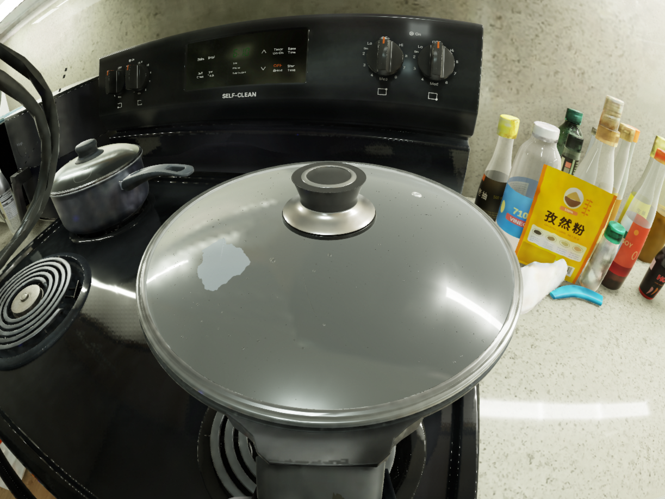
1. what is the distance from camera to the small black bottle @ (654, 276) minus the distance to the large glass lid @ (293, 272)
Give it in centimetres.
~19.0 cm
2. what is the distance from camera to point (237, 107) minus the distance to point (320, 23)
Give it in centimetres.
~8.9 cm
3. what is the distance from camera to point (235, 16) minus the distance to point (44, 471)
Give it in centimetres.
~35.7 cm
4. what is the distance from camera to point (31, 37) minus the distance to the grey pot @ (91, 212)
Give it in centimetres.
~17.3 cm
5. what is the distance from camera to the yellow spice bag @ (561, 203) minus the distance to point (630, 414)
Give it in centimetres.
~14.1 cm
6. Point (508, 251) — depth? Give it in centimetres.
~20.7 cm
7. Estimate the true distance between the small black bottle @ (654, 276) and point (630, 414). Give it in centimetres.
~26.4 cm
